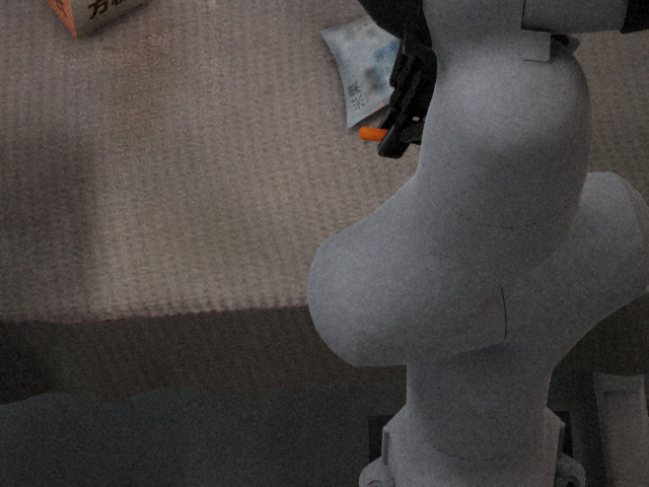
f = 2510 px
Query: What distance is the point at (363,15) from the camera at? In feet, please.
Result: Around 7.8 feet.
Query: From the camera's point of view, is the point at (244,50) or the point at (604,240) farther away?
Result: The point at (244,50).
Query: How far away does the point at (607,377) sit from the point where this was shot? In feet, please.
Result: Around 9.6 feet.
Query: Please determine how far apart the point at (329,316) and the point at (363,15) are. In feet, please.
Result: Around 2.2 feet.
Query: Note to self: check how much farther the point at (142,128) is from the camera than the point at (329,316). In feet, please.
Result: Around 1.8 feet.
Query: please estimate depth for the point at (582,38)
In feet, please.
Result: Around 7.7 feet.
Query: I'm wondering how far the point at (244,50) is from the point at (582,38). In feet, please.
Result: Around 1.0 feet.
